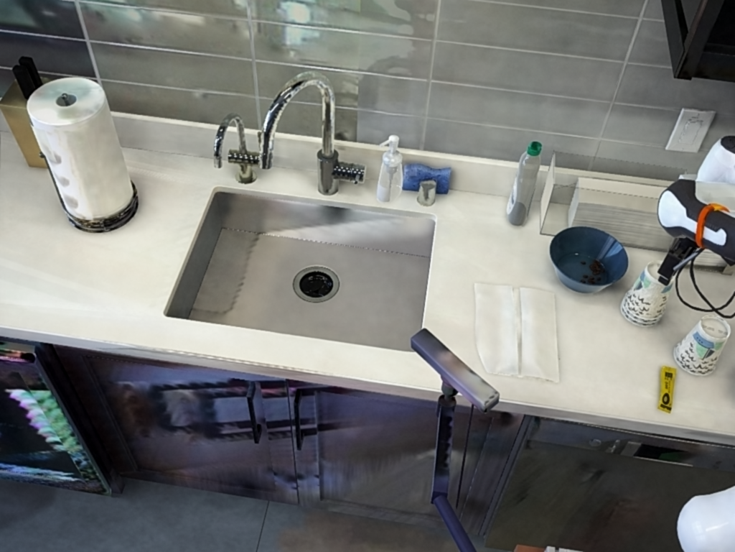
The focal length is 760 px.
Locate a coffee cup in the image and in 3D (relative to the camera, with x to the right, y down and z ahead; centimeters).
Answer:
(703, 336), at (67.5, 12.0, 152.6)

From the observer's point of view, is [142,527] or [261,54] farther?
[142,527]

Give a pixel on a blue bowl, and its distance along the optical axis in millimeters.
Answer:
(568,253), 1786 millimeters

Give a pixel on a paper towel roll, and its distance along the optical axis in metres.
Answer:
(86, 125), 1.568 metres

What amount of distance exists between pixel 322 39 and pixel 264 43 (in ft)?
0.44

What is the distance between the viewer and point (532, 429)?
62.83 inches

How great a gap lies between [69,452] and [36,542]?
40.5 cm

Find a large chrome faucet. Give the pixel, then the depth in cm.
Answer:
[269, 118], 155.5 cm

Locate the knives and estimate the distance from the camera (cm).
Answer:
[30,75], 175.8 cm

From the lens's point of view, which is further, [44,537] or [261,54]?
[44,537]

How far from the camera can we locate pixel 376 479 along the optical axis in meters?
1.98

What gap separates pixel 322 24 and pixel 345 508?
4.243ft

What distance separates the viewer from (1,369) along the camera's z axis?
5.515 ft

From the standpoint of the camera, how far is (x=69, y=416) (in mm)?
1852

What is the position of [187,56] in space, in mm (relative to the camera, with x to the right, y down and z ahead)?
(-414, -505, 1750)

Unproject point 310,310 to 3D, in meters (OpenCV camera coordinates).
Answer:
(-0.141, 0.084, 1.872)

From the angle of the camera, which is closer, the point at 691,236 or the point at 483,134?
the point at 691,236

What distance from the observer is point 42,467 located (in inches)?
82.44

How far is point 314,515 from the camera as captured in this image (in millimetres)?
2258

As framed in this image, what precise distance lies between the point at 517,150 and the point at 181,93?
818 mm

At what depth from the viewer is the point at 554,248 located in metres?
1.74

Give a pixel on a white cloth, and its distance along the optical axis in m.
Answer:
[524,348], 1.614 m

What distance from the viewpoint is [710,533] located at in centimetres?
107.8
